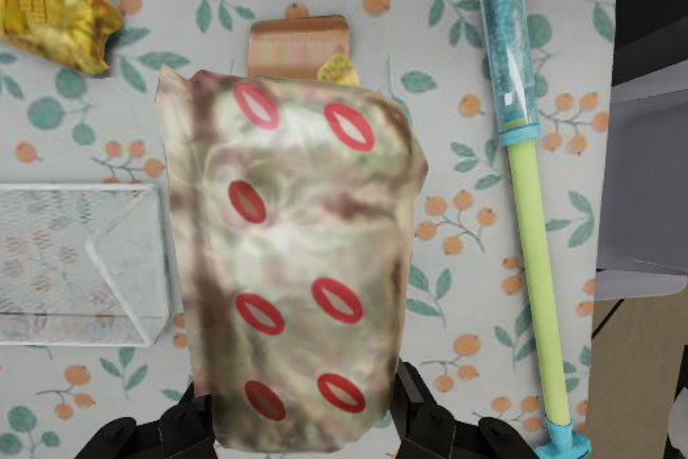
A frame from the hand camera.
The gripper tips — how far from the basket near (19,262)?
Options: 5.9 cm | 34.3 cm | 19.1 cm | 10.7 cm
34.3 cm
